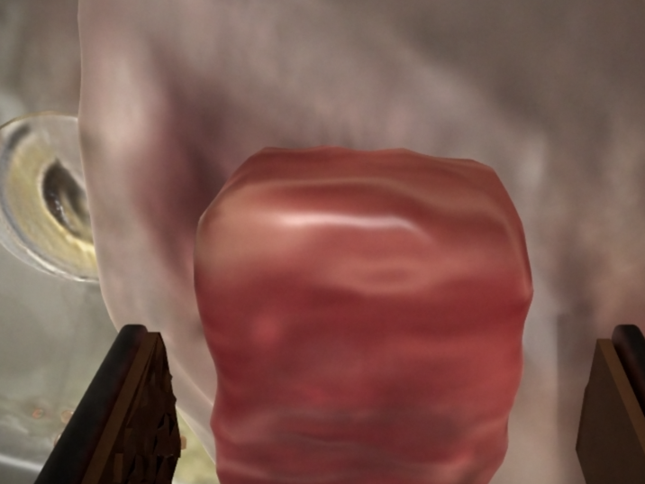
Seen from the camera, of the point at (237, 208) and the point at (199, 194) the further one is the point at (199, 194).
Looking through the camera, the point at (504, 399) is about 11.4 centimeters away.
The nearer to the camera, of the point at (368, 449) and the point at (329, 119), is the point at (368, 449).
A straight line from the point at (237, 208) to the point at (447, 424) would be 4.8 centimeters long.
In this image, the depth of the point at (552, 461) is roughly 14.0 centimeters.
